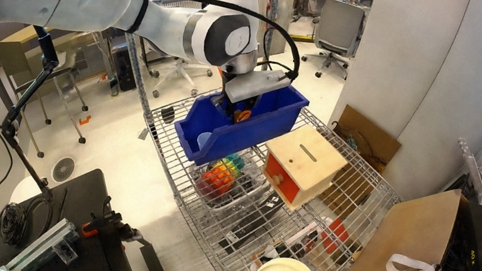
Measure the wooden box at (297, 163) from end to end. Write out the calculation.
True span ~ 18.3 cm
Edge pixels: (271, 184), (328, 141)
Span in pixels = sqrt((328 - 271)**2 + (184 - 141)**2) = 71 px
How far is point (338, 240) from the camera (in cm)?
45.1
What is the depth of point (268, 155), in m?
0.52
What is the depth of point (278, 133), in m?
0.65
